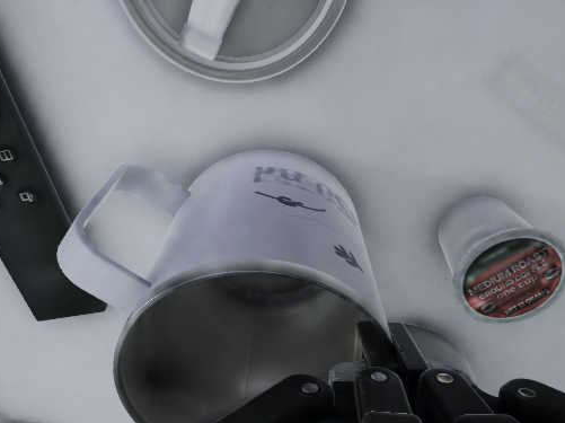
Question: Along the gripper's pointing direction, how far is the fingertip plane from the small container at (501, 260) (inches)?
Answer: Looking down the gripper's axis, the fingertips are behind the small container at (501, 260) by 1.2 in.

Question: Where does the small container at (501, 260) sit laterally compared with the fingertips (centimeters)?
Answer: With respect to the gripper tips, the lateral displacement of the small container at (501, 260) is 5.6 cm right.

